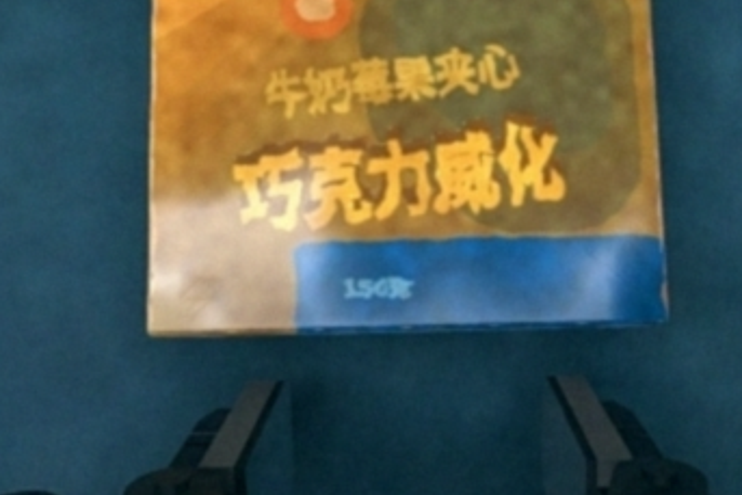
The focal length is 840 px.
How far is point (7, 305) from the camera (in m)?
0.166
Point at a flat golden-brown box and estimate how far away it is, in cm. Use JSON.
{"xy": [479, 24], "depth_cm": 14.5}
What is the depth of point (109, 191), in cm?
16.9
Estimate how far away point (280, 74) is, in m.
0.144
